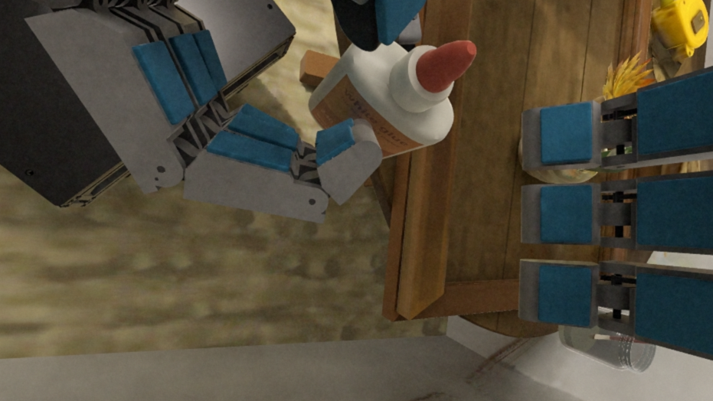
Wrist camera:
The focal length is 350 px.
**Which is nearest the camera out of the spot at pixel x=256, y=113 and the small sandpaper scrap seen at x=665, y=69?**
The spot at pixel x=256, y=113.

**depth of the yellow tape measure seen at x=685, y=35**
Around 519mm.

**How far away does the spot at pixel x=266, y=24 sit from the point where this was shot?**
Around 732mm.

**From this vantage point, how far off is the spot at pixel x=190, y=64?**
Around 165mm.

